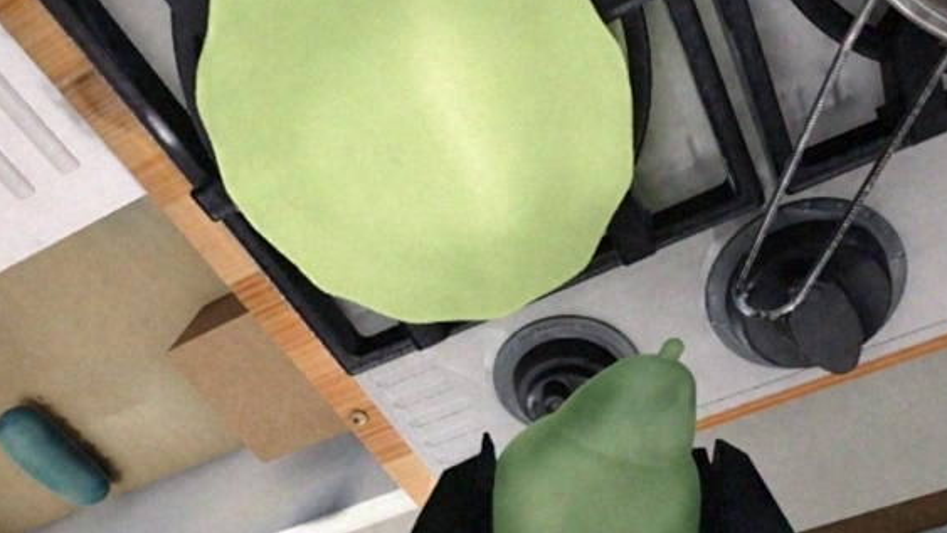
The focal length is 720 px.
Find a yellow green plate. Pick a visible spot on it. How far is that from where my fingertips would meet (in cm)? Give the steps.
Where the fingertips would meet: pixel (592, 488), depth ≈ 13.9 cm
Yellow green plate: pixel (386, 111), depth ≈ 16.8 cm
Ahead = object depth − fingertip depth = 16.8 − 13.9 = 2.9 cm
Right of the fingertips ≈ -4.7 cm
Down from the fingertips ≈ -8.1 cm
Total distance = √(ahead² + right² + down²) = √(2.9² + (-4.7)² + (-8.1)²) = 9.8 cm
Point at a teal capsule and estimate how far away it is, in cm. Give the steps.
Position in the image: (21, 427)
Edges: (1, 412), (99, 504)
Span in the image = √((99 − 1)² + (504 − 412)²) = 134 px
Real span ≈ 6.8 cm
Distance from the camera = focal length × real span ÷ span in the image = 720 × 6.8 ÷ 134 = 36.5 cm
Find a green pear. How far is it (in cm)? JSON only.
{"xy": [611, 481], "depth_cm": 11.6}
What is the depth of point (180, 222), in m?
0.22
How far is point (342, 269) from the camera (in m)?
0.18
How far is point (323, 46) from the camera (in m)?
0.16
